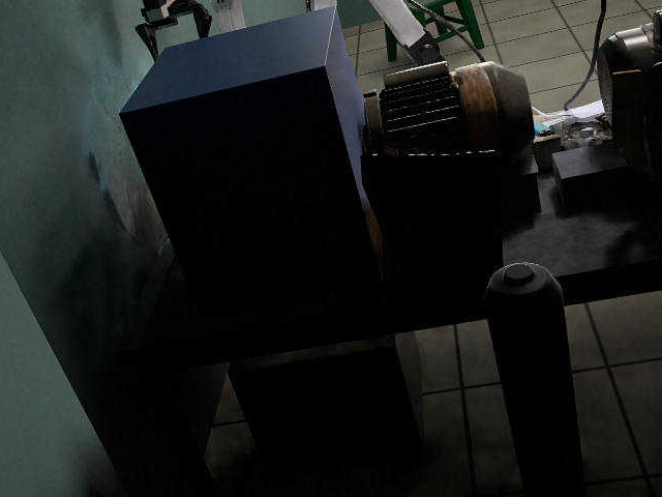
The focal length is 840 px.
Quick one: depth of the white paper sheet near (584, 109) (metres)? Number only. 1.67
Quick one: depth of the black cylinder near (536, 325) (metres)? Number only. 1.15
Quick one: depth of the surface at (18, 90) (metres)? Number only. 1.24
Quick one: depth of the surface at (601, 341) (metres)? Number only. 1.69
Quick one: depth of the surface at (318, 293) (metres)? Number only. 1.36
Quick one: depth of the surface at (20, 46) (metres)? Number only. 1.26
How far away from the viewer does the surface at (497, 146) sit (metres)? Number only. 1.35
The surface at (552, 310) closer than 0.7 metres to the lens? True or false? False.
